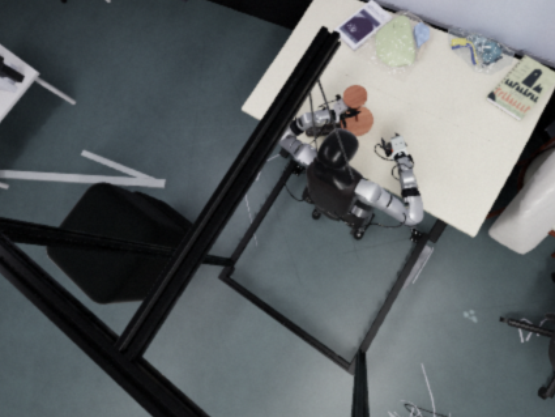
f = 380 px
How far away does the book @ (351,37) sit from the point where this was shot in meters? A rough figure will do. Digits only. Answer: 1.8
How far away does the point at (434,154) sit from the point where this was shot in meters? A rough figure will do. Digits only. Answer: 1.6
How far away does the clear plastic bag @ (500,56) sit from the point where this was shot in meters? A rough figure will do. Digits only. Answer: 1.6
How far away does the point at (451,132) sit from the point where this was shot in meters? A rough figure will do. Digits only. Answer: 1.6
How far away does the point at (513,187) sit from the point where this was shot in meters? A rough figure will do. Digits only. Answer: 2.3
How far away does the point at (440,306) sit from the point where this was shot in meters? A rough figure will do. Digits only. Answer: 2.2
